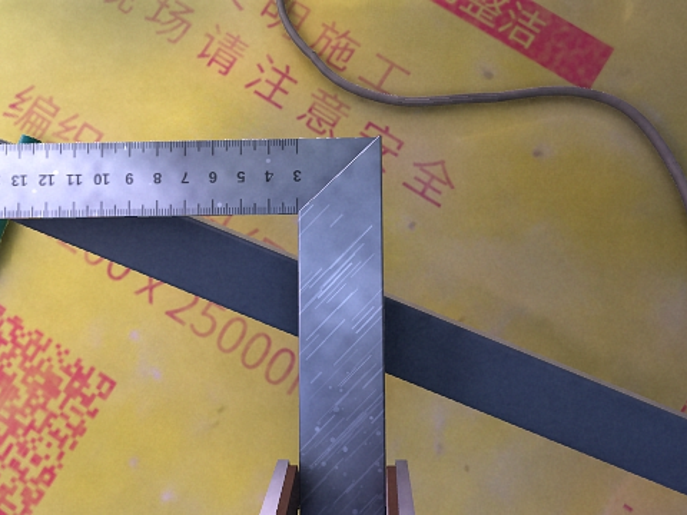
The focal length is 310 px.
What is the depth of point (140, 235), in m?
0.13
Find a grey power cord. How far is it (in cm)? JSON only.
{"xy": [332, 76], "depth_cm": 23.8}
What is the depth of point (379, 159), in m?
0.10
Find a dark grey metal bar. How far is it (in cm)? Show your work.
Pixel: (600, 409)
Opposite edges: (586, 454), (614, 385)
Apparent span = sqrt((614 - 586)**2 + (454 - 385)**2) = 74 px
True span ~ 3.1 cm
Depth = focal length * true span / apparent span = 310 * 3.1 / 74 = 13.0 cm
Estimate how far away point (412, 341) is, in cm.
12.9
